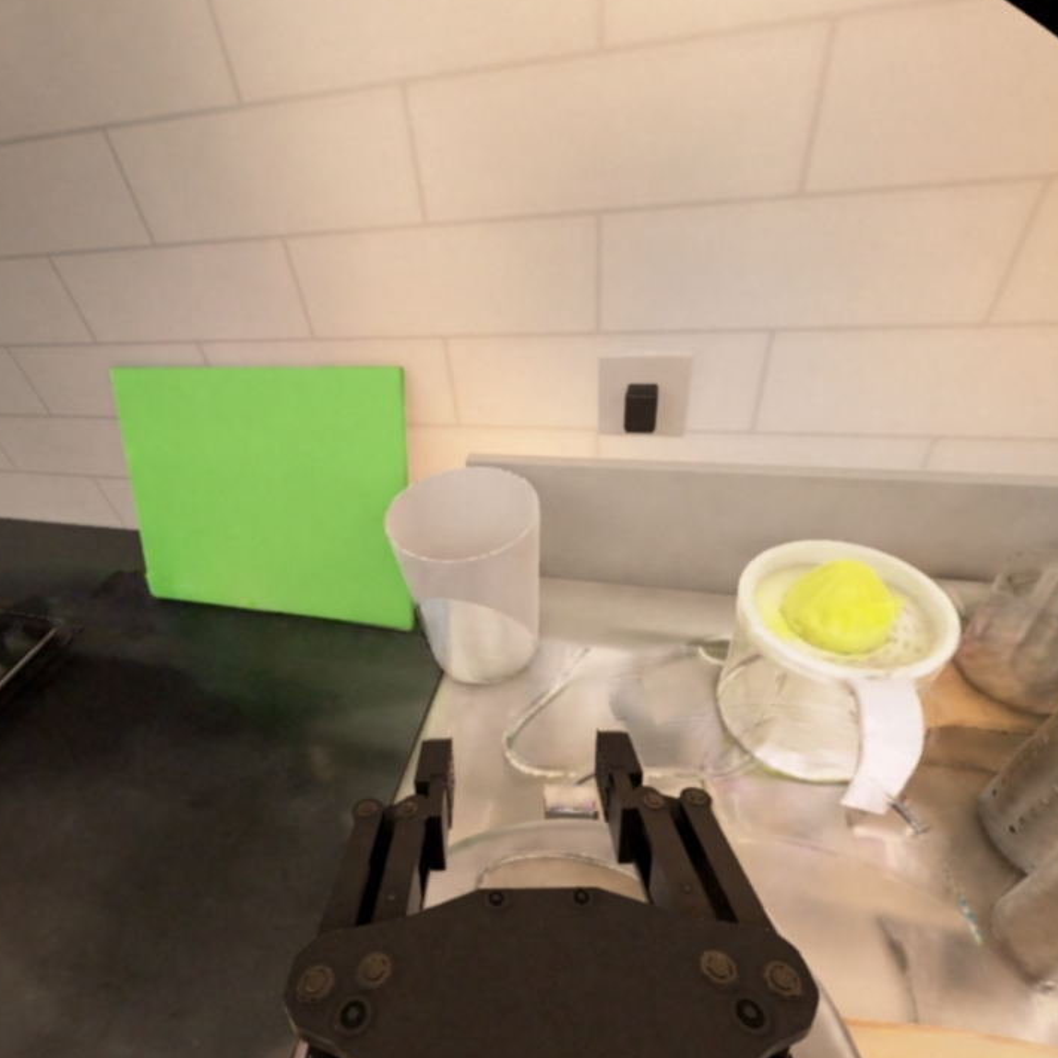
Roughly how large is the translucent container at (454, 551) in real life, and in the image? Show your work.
Real size ≈ 22.5 cm
Edges: (462, 467), (462, 679)
Apparent size = 679 - 467 = 212 px
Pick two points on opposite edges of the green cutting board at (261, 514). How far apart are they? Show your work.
Real size ≈ 29.9 cm
Edges: (261, 367), (262, 609)
Apparent size = √((262 - 261)² + (609 - 367)²) = 242 px
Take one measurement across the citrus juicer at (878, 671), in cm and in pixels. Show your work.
Real size ≈ 19.5 cm
Edges: (804, 541), (922, 749)
Apparent size = √((922 - 804)² + (749 - 541)²) = 239 px
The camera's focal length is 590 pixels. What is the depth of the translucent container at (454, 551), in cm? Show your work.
Depth = focal length × real size / apparent size = 590 × 22.5 / 212 = 62.6 cm
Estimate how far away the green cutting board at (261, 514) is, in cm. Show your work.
Depth = focal length × real size / apparent size = 590 × 29.9 / 242 = 72.9 cm
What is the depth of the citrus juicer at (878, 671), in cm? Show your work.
Depth = focal length × real size / apparent size = 590 × 19.5 / 239 = 48.1 cm
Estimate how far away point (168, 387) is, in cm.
70.9
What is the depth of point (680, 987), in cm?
9.9
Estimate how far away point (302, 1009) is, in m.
0.098
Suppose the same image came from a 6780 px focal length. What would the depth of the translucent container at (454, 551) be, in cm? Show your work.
Depth = focal length × real size / apparent size = 6780 × 22.5 / 212 = 719.6 cm
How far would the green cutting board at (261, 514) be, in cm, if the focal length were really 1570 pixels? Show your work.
Depth = focal length × real size / apparent size = 1570 × 29.9 / 242 = 194.0 cm
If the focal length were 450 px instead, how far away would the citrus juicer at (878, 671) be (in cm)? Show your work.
Depth = focal length × real size / apparent size = 450 × 19.5 / 239 = 36.7 cm
